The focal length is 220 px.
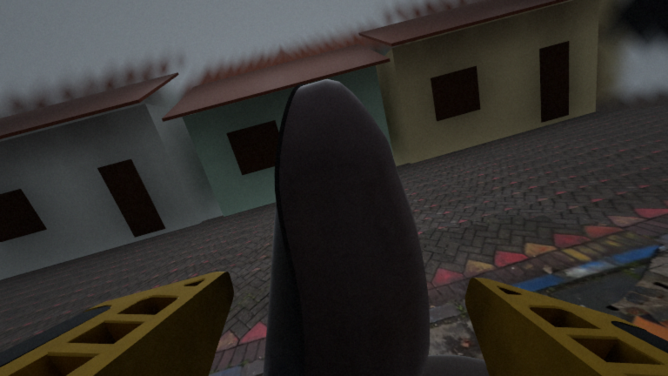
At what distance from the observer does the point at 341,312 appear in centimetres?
8.3

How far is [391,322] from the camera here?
0.091 metres

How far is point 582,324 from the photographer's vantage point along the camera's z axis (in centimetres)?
5.9

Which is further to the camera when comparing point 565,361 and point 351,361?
point 351,361

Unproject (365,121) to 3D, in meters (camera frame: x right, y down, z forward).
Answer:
(0.012, -0.026, 0.086)

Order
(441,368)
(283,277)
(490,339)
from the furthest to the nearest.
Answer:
(441,368)
(283,277)
(490,339)

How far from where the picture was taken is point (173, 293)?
71 millimetres

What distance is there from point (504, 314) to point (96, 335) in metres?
0.112

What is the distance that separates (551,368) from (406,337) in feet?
0.173

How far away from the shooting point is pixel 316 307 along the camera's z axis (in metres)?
0.081

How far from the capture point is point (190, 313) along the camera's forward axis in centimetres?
6.8

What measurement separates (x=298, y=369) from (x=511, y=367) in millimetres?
75

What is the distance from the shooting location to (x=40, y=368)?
0.045m

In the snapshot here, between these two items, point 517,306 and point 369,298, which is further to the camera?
point 369,298

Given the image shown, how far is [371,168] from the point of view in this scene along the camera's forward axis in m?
0.079

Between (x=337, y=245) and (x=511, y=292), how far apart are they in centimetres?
6.0

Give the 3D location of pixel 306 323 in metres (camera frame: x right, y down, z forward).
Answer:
(-0.010, 0.050, 0.082)
